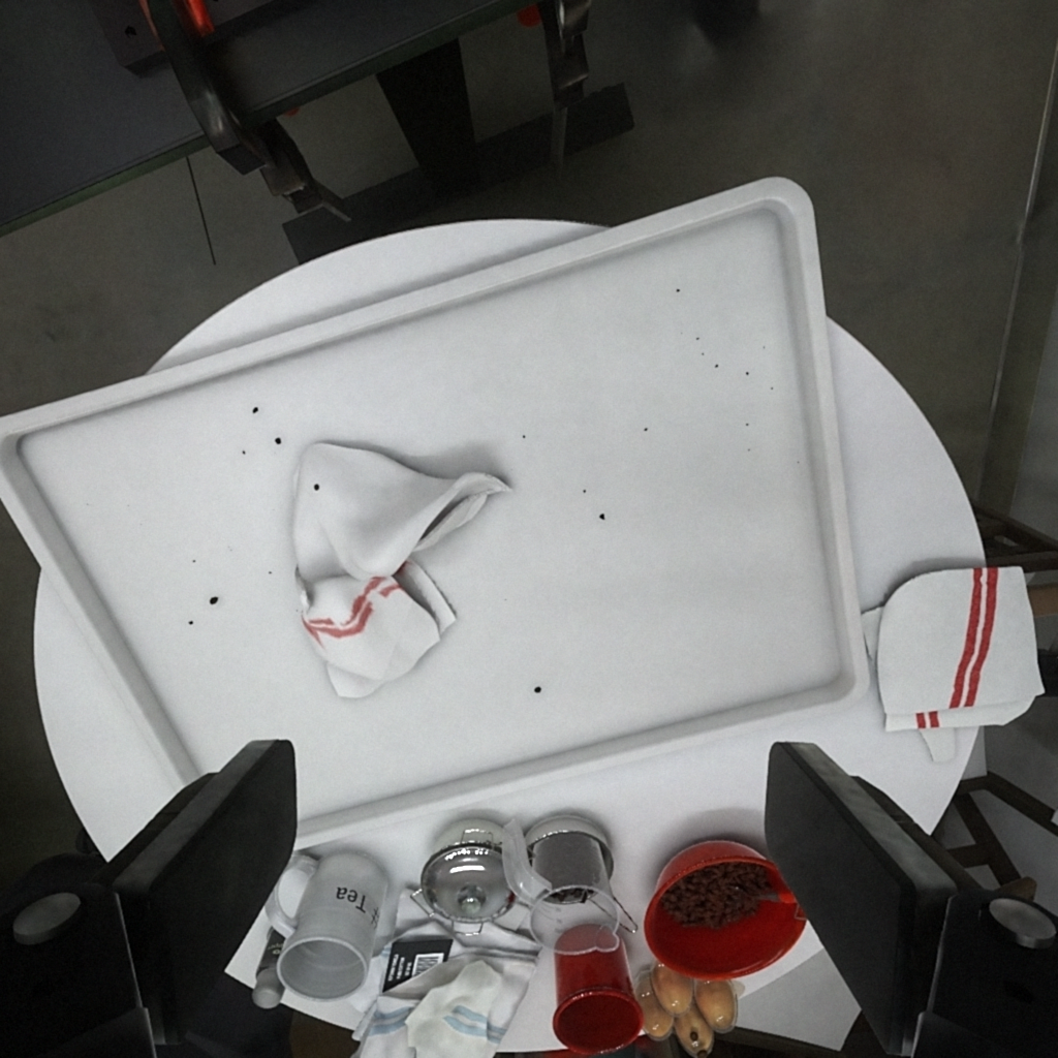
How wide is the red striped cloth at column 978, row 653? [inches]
It measures about 6.1in.
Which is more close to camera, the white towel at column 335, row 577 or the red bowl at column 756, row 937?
Should be the white towel.
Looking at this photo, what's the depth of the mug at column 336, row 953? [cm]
59.7cm, roughly.
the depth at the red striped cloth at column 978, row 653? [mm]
555mm or so.
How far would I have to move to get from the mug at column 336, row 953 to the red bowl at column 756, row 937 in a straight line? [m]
Around 0.434m.
